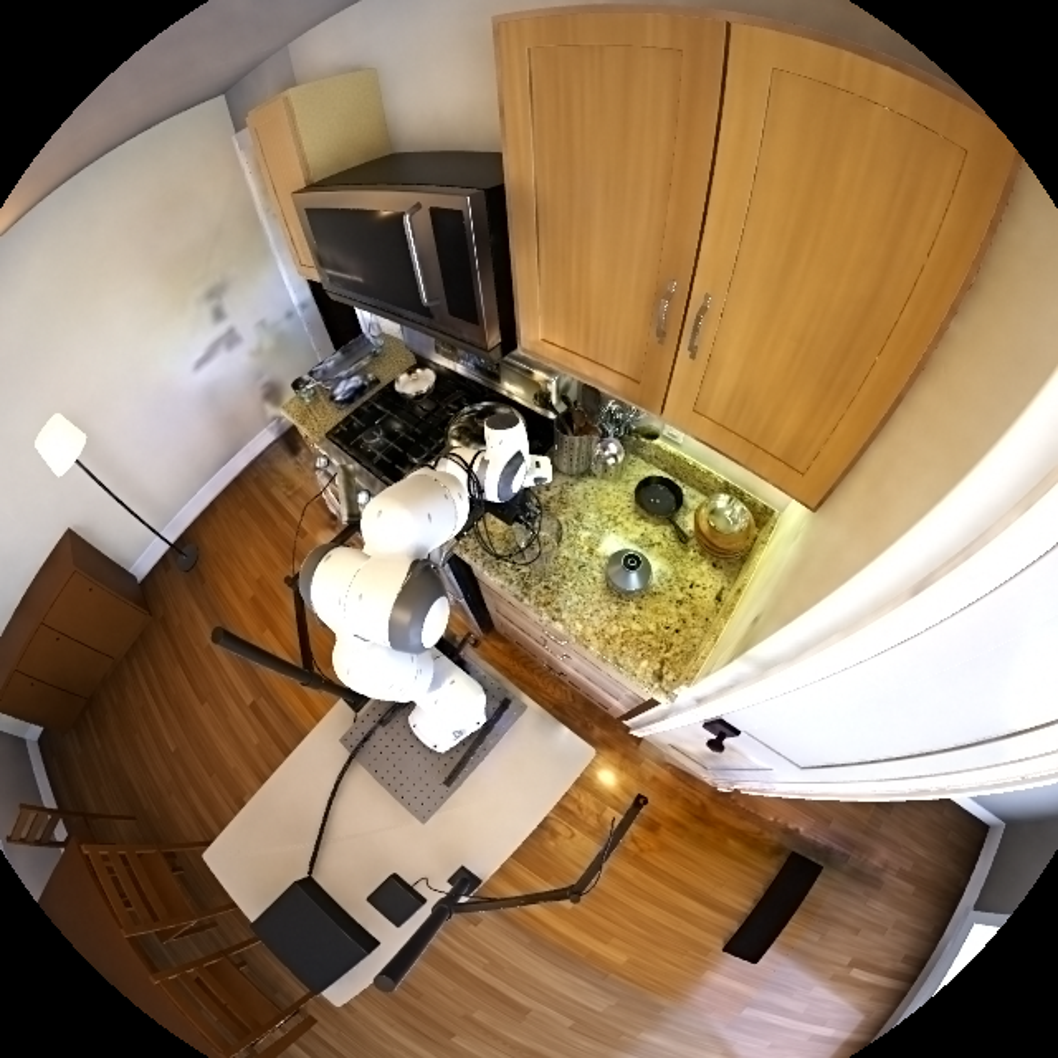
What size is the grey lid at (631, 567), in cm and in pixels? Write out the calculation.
True size ~ 12.9 cm
Opposite edges: (611, 588), (644, 555)
Size in pixels = sqrt((644 - 611)**2 + (588 - 555)**2) = 47 px
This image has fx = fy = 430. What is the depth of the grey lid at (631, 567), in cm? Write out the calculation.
Depth = focal length * true size / size in pixels = 430 * 12.9 / 47 = 118.0 cm
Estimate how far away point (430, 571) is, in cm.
51.3
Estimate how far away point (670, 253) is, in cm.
53.3
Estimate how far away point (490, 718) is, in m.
1.049
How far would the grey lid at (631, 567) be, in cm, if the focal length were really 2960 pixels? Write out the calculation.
Depth = focal length * true size / size in pixels = 2960 * 12.9 / 47 = 812.4 cm
